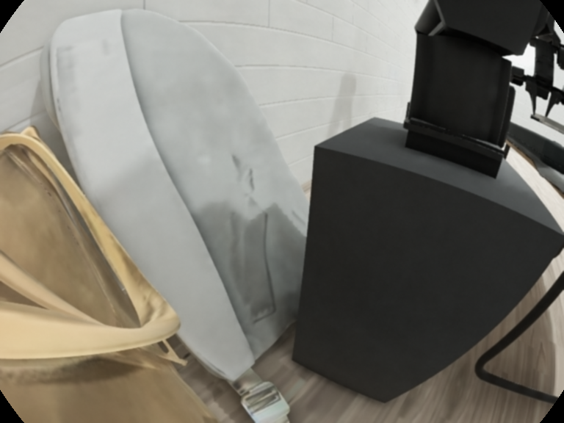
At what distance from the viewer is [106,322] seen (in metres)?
0.108

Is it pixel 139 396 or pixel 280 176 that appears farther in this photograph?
pixel 280 176

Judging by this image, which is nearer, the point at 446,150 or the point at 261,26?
the point at 446,150

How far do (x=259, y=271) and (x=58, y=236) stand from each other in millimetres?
208

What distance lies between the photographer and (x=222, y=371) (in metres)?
0.182

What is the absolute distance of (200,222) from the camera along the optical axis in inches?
9.03

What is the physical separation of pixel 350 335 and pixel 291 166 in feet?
1.534

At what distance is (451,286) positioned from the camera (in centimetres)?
9.6

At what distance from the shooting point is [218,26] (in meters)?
0.270

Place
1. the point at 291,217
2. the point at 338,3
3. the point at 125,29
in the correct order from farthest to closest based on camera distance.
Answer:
the point at 338,3 → the point at 291,217 → the point at 125,29

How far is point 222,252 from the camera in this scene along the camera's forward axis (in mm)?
242

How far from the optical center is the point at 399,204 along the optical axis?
0.097m

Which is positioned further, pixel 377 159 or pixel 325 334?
pixel 325 334

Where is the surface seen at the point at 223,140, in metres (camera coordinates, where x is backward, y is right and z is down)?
(-0.251, -0.067, -0.082)

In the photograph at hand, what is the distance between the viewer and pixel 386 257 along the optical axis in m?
0.114

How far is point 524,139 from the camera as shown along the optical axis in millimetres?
226

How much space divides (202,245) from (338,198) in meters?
0.147

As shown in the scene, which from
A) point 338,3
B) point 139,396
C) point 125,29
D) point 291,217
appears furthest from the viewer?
point 338,3

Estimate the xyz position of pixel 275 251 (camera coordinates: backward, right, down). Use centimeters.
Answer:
(-28.2, -0.9, 5.0)

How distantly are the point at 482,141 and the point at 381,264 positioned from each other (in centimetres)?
9.4

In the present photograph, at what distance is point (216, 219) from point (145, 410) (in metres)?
0.194

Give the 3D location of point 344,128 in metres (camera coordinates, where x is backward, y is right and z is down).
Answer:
(-0.714, 0.209, -0.276)

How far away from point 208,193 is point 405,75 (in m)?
1.371
